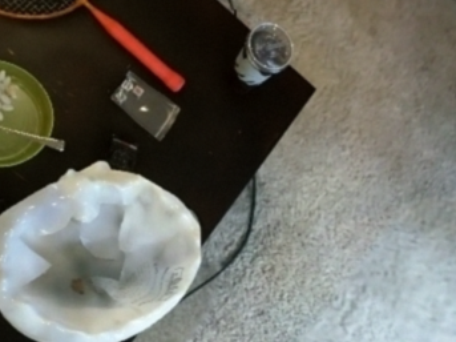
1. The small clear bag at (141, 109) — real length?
Lengthwise, the small clear bag at (141, 109) comes in at around 0.11 m.
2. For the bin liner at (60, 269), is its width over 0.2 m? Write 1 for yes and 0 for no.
1
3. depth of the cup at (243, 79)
The cup at (243, 79) lies at roughly 1.25 m from the camera.
